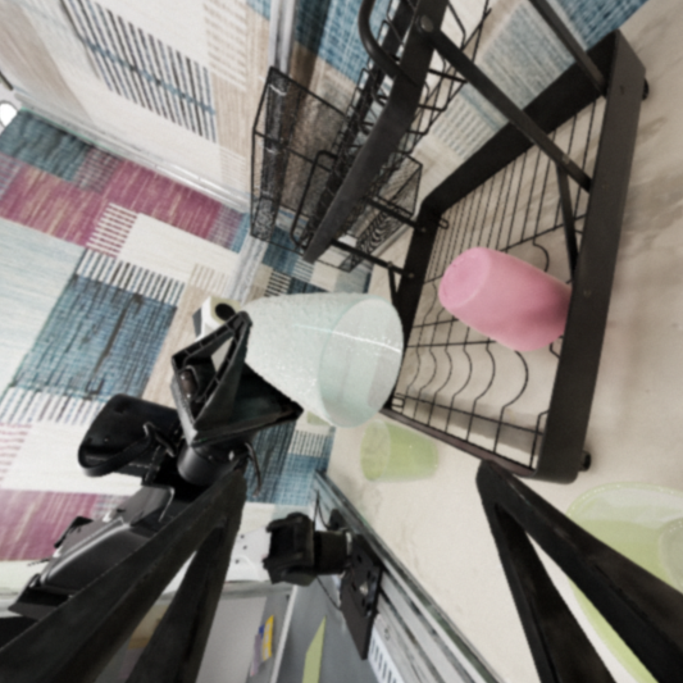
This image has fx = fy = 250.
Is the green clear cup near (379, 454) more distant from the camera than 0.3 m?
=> yes
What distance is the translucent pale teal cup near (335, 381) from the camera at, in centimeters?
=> 19.2 cm
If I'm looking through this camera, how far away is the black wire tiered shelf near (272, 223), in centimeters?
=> 62.3 cm
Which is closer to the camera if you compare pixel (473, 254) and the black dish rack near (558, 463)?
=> the black dish rack near (558, 463)
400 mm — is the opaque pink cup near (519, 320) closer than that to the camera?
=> yes
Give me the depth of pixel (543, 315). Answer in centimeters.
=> 20.4 cm
